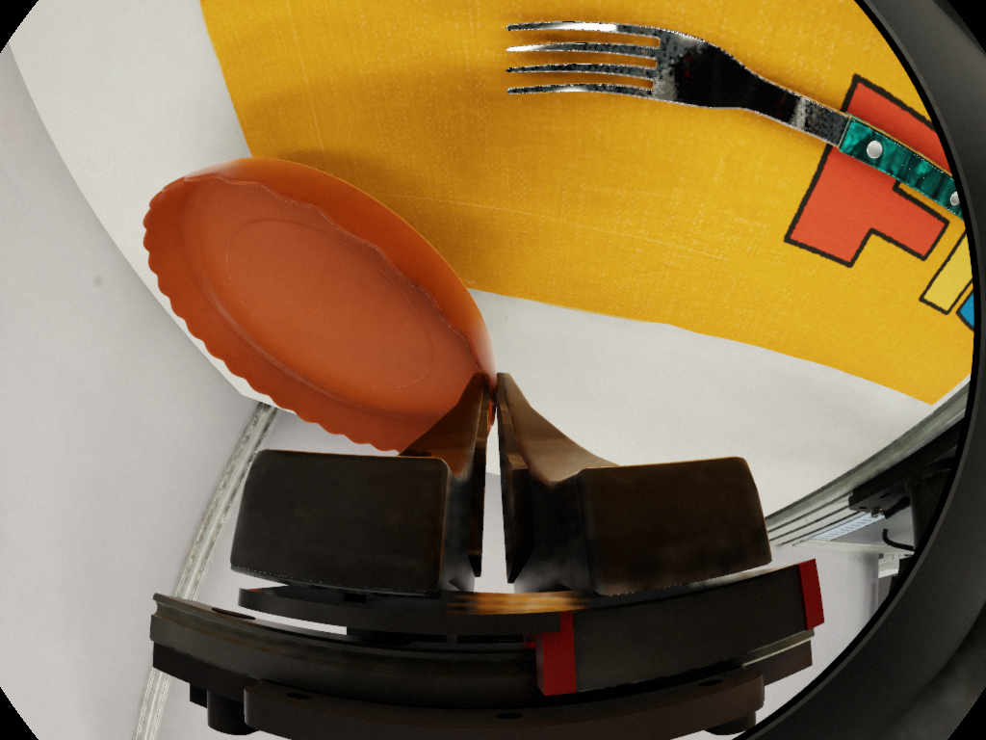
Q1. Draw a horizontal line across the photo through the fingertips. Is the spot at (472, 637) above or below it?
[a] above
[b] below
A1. [b] below

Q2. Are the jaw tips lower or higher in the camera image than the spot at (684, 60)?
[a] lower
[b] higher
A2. [a] lower

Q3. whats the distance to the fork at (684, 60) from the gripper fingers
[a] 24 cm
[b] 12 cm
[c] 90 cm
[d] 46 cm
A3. [b] 12 cm

